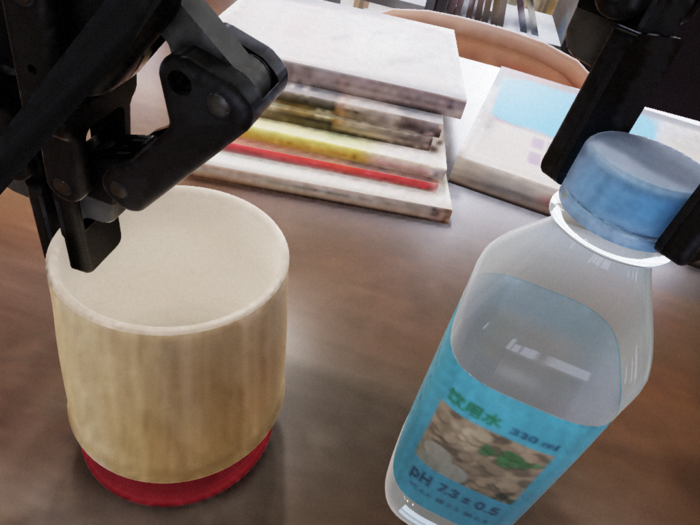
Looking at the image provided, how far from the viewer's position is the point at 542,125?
0.54 metres

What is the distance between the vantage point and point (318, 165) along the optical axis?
1.342ft

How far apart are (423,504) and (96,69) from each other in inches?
6.98

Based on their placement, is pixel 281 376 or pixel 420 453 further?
pixel 281 376

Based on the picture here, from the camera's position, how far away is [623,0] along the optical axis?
0.11 metres

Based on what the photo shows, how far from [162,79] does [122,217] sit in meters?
0.10

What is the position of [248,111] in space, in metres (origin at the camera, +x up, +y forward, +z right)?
(0.035, 0.117, -0.024)

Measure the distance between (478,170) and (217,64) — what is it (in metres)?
0.37

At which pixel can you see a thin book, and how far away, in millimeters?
[434,164], 413 millimeters

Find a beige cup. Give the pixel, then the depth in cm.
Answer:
(160, 379), 15.7 cm

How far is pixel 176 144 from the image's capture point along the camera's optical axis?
128 mm

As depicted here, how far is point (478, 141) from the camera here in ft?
1.57

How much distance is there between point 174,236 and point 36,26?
0.12 m

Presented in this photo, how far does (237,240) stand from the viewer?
216mm

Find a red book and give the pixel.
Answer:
[268,150]

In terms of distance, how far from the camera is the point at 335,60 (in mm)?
434

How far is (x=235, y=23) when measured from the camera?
1.509 ft

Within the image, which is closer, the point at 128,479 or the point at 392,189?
the point at 128,479

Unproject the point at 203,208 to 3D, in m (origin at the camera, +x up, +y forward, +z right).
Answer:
(0.023, 0.208, -0.061)
